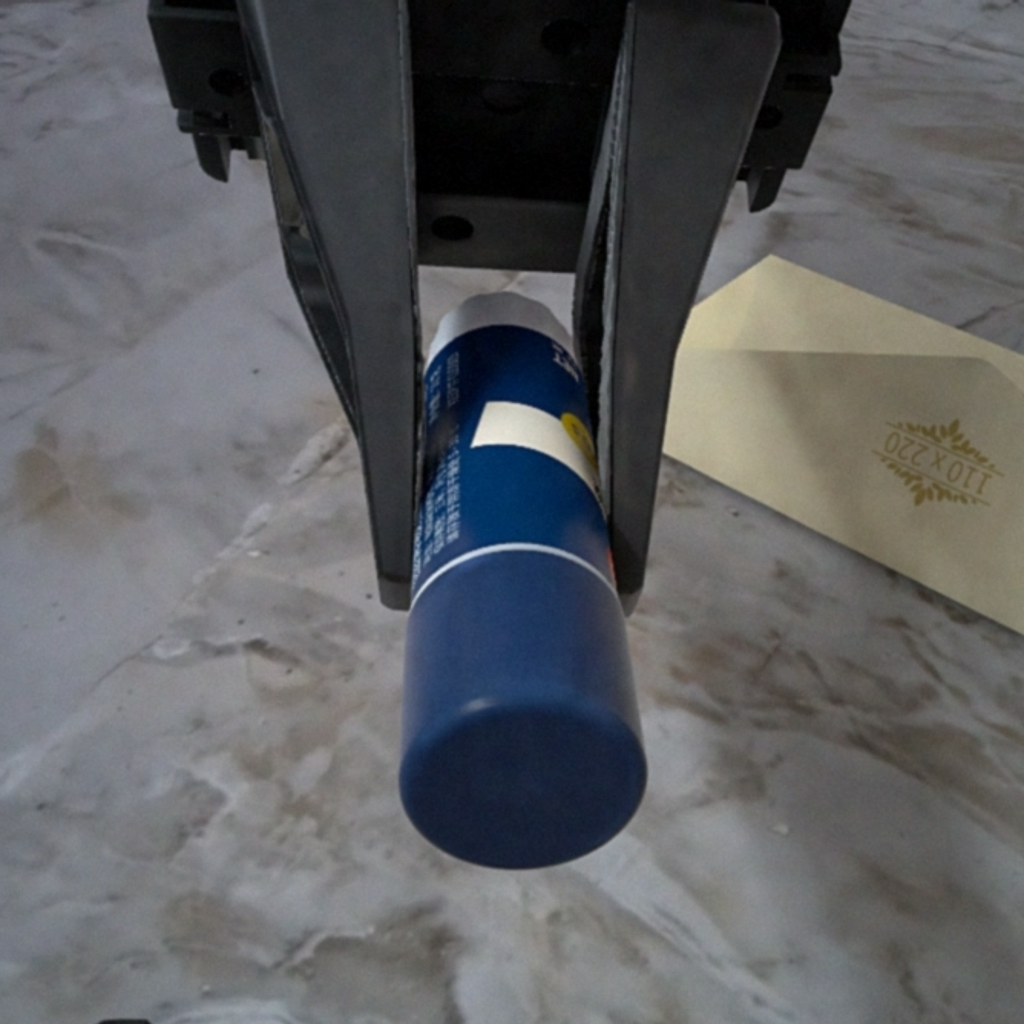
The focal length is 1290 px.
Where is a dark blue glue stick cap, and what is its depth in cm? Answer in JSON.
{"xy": [502, 704], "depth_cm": 12.5}
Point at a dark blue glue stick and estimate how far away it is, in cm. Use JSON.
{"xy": [521, 399], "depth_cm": 17.3}
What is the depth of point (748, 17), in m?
0.169
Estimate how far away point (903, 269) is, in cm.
43.9
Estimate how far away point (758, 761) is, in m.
0.288
